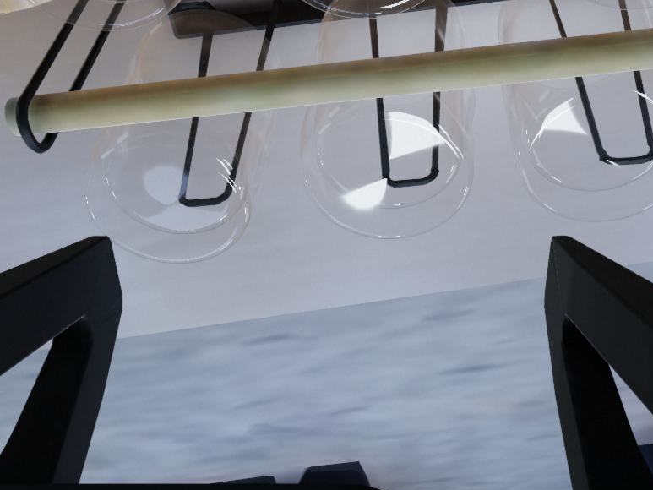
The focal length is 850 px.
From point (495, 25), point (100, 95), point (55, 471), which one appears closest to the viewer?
point (55, 471)

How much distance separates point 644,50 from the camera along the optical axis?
0.822 feet

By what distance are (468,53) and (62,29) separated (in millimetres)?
148

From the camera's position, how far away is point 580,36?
0.257 metres

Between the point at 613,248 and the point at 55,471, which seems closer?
the point at 55,471

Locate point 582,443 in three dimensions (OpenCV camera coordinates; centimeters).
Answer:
(3.6, 2.8, 11.8)

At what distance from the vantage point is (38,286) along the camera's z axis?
11.5 centimetres

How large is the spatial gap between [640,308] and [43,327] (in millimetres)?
77

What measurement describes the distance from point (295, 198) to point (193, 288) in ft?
0.374

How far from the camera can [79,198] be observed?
550 mm

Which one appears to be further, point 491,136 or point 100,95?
point 491,136

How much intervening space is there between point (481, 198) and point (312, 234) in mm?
113

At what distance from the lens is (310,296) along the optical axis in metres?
0.599

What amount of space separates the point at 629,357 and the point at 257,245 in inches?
18.86

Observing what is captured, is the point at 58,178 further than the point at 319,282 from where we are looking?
No

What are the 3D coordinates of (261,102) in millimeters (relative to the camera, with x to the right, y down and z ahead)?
(-21, -46, 274)

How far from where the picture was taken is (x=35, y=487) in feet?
0.206

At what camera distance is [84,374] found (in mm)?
131

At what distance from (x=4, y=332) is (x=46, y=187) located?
1.516 ft

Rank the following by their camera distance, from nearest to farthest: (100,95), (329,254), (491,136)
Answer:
(100,95) < (491,136) < (329,254)

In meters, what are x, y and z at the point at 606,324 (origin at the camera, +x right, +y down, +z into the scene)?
(0.035, 0.010, 0.104)

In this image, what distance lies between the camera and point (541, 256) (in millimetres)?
557

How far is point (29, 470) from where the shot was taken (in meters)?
0.122
